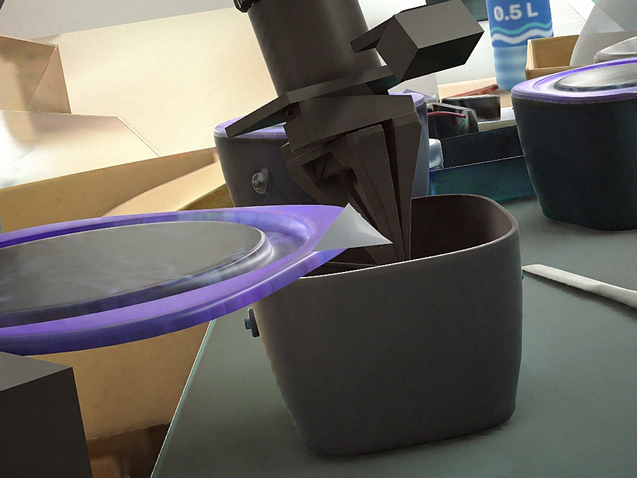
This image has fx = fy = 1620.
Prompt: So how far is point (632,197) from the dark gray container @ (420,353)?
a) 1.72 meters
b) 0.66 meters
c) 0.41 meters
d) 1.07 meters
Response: c

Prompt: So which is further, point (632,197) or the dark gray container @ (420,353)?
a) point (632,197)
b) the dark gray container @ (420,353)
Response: a

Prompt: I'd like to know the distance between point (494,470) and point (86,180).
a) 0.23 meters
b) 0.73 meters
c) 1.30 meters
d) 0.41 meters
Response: c

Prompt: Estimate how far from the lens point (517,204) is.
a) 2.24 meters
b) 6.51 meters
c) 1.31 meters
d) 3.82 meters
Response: c

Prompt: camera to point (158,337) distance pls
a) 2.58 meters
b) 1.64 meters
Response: b

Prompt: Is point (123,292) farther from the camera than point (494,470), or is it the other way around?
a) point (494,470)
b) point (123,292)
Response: a

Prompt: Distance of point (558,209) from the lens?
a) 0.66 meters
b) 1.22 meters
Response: b

